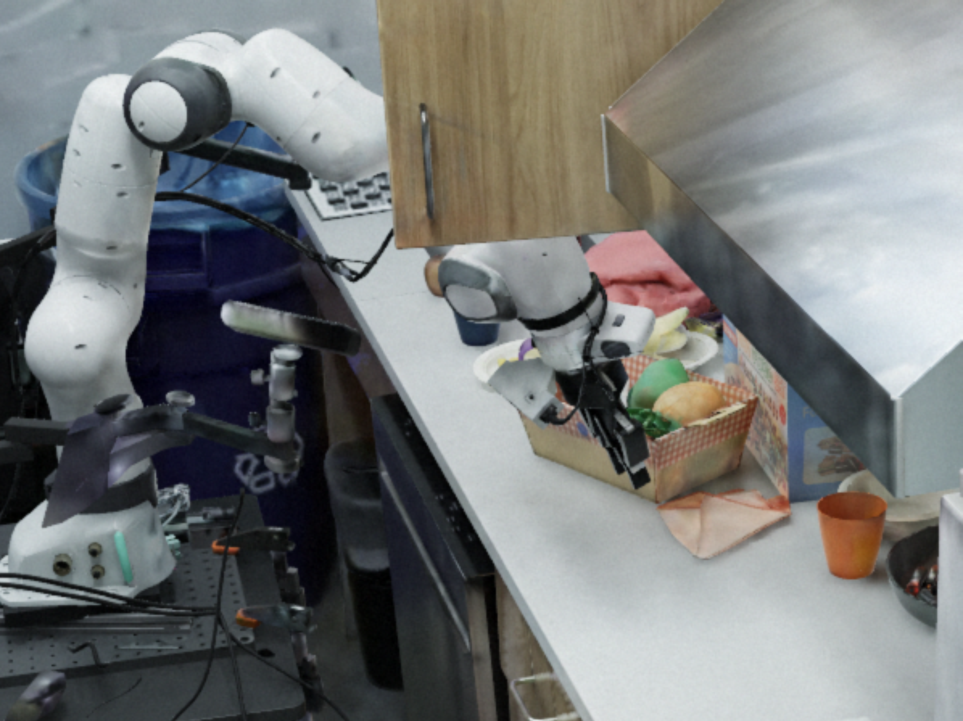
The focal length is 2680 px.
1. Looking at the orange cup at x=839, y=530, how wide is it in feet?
0.2 feet
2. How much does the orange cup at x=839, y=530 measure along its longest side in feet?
0.3 feet
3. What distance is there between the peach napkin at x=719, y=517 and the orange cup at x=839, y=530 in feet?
0.7 feet
